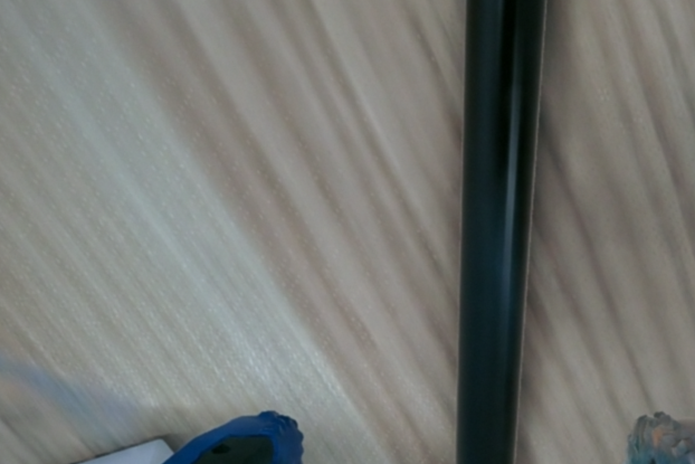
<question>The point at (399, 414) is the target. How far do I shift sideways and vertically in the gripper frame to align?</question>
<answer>1.0 cm to the left; 3.6 cm down</answer>
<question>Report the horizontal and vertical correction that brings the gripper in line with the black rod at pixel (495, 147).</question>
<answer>0.5 cm to the right; 2.6 cm up</answer>
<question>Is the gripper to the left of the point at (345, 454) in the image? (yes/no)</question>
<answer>no</answer>
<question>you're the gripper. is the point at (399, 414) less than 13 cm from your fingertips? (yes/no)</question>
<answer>yes</answer>
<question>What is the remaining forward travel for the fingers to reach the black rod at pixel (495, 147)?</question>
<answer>2.9 cm</answer>
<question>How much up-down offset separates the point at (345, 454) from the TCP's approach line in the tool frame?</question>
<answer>4.7 cm down</answer>
